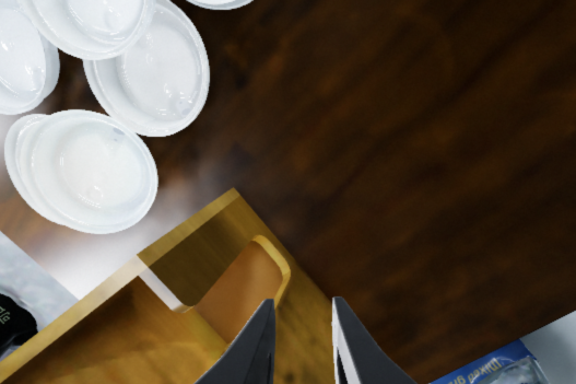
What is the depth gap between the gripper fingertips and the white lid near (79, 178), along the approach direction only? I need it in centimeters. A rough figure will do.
15 centimeters

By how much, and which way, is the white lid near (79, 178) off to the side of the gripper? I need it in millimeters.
Left 172 millimeters

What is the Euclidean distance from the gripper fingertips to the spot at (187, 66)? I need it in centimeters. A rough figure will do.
19 centimeters

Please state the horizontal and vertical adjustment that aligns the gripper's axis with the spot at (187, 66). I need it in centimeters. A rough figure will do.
Left 8 centimeters, up 7 centimeters

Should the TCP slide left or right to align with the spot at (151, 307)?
Left

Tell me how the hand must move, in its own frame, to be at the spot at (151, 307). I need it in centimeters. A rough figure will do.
Left 13 centimeters, down 11 centimeters, forward 12 centimeters

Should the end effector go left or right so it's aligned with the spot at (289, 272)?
Left

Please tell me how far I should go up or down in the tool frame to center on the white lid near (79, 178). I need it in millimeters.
Down 12 millimeters

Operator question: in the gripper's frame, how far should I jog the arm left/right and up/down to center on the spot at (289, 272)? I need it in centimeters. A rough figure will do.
Left 1 centimeter, then down 8 centimeters

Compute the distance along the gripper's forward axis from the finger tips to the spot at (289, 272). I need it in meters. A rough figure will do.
0.12 meters

